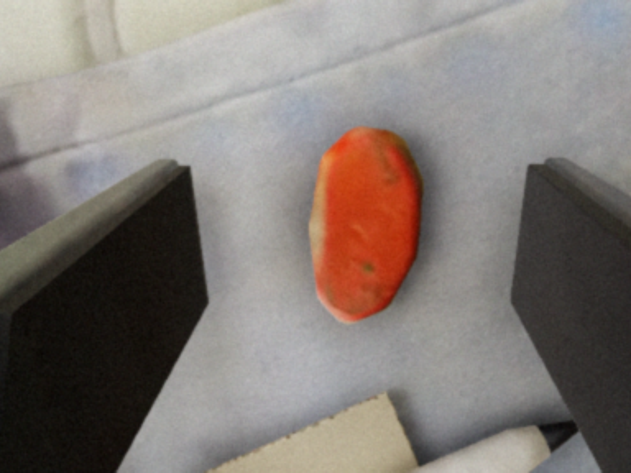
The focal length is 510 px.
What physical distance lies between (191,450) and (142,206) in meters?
0.077

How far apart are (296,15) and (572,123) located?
0.203 feet

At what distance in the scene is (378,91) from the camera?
0.105 metres

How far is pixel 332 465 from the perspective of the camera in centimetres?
11.6

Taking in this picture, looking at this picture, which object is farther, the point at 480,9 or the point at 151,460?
the point at 151,460

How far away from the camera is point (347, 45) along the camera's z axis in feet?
0.339

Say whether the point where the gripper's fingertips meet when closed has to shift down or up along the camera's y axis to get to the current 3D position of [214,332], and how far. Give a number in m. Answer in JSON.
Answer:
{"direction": "down", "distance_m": 0.022}

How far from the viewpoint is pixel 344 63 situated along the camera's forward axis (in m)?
0.104

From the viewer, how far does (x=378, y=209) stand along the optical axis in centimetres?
10.3

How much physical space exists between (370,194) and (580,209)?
4.5 centimetres

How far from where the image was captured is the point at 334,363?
11.8cm

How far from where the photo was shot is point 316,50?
4.11 inches

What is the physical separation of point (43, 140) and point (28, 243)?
6.6 cm

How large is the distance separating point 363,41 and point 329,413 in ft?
0.274

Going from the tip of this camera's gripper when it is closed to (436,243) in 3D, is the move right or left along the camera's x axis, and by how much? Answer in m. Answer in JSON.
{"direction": "right", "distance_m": 0.018}

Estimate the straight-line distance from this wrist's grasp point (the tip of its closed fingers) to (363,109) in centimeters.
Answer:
2.9

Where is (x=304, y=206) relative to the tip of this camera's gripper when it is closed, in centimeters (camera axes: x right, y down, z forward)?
(-1.1, -0.7, 1.7)

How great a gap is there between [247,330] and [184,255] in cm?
3.5

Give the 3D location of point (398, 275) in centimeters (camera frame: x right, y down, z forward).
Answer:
(1.8, 0.8, 10.7)

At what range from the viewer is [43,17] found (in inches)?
4.46

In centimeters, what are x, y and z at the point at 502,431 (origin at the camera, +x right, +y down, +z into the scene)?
(4.4, 4.6, 11.7)

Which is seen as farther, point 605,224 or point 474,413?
point 474,413

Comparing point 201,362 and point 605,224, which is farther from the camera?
point 201,362

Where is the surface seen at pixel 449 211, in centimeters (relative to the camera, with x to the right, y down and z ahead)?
(3.0, -0.6, 11.0)

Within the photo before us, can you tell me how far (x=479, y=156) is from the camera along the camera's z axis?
10.7cm

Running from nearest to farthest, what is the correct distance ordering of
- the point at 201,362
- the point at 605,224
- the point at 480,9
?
the point at 605,224
the point at 480,9
the point at 201,362

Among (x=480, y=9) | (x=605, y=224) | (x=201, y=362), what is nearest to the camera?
(x=605, y=224)
